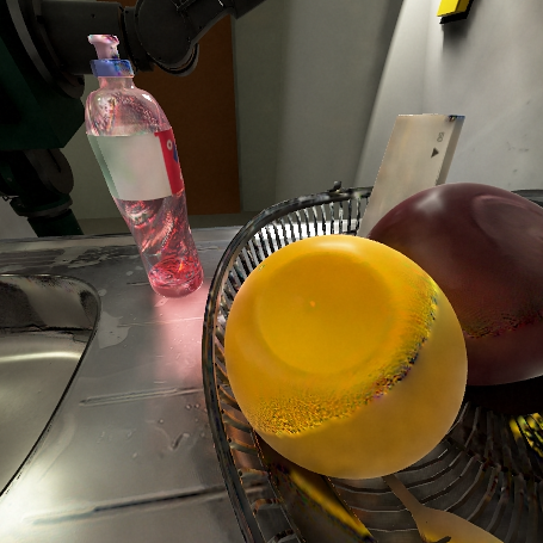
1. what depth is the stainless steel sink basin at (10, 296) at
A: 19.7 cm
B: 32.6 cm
B
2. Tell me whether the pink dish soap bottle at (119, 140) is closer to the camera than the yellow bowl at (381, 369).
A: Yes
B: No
B
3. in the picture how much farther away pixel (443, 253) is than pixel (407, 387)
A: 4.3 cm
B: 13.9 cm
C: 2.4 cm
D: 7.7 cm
D
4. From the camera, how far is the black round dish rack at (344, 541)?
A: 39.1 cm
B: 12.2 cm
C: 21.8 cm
B
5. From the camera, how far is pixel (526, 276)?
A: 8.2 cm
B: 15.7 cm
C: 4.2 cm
B
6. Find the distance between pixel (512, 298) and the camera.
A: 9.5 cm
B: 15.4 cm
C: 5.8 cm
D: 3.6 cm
B
